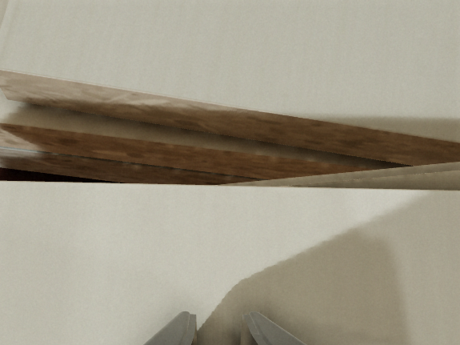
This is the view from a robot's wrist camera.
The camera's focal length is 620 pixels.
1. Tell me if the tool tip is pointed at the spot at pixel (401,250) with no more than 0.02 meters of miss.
No.
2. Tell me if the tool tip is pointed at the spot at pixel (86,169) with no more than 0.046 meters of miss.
No.
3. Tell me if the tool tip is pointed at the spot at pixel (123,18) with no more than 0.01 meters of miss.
No.
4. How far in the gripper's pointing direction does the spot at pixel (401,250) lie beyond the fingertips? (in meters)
Approx. 0.016 meters.
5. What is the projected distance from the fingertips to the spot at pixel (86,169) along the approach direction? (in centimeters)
Approx. 12.5 centimeters.
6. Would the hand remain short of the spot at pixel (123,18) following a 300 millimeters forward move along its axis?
No.
